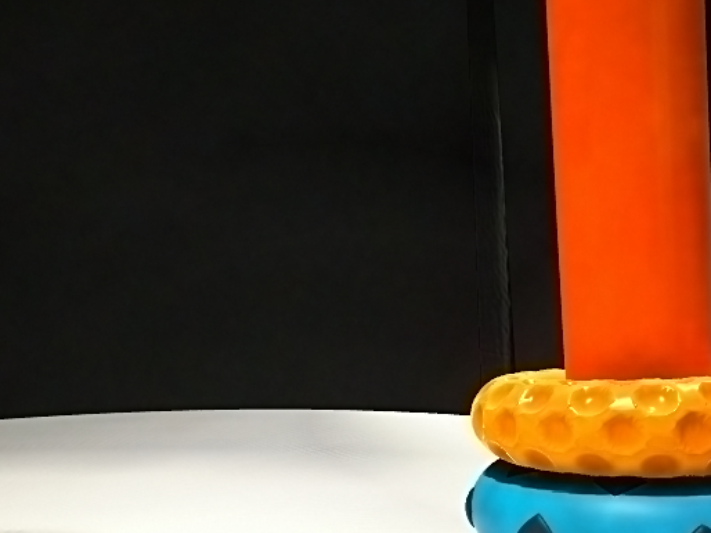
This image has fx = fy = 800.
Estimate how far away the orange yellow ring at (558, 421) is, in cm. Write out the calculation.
Physical size: about 2.2 cm
Opposite edges: (633, 380), (636, 476)
Apparent size = sqrt((636 - 633)^2 + (476 - 380)^2) = 96 px
Distance from the camera = focal length * physical size / apparent size = 800 * 2.2 / 96 = 18.3 cm
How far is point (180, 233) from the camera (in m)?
1.430
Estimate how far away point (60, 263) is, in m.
1.297
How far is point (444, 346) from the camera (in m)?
1.842
